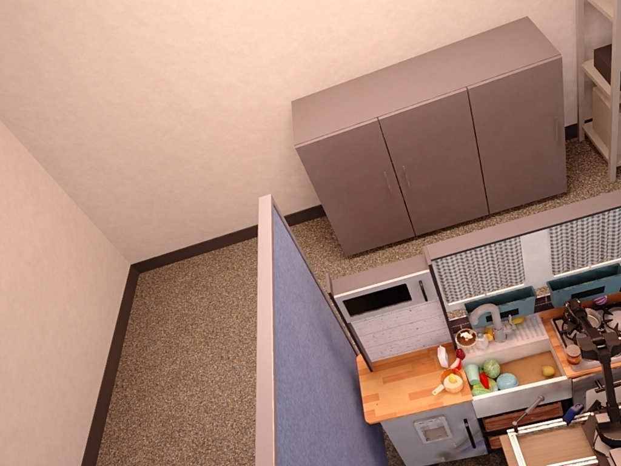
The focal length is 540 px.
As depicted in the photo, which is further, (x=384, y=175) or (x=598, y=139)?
(x=598, y=139)

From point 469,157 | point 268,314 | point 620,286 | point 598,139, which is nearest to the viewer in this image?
point 268,314

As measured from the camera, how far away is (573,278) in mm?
1892

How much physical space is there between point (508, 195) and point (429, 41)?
0.94m

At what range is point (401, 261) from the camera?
177.5 cm

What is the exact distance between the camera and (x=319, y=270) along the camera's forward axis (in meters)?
3.30

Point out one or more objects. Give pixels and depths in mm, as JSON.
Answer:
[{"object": "orange container", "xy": [456, 386], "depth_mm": 1934}, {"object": "microwave door", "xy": [404, 293], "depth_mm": 1780}, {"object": "tap spout", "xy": [496, 315], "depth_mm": 1891}]

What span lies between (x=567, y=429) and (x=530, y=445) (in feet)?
0.41

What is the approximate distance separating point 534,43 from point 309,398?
6.662 ft

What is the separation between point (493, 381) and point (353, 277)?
696 millimetres

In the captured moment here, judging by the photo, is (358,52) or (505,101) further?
(358,52)

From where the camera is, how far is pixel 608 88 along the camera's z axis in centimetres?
271.6

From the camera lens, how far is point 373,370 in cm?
210.0

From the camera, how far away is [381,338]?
2020 millimetres

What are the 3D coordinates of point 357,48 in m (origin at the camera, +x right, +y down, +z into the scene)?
(0.248, -0.972, 2.838)

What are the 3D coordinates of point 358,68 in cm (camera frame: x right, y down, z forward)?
(25.8, -89.0, 291.7)

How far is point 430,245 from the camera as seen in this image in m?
1.73

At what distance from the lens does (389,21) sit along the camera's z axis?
274.7 cm
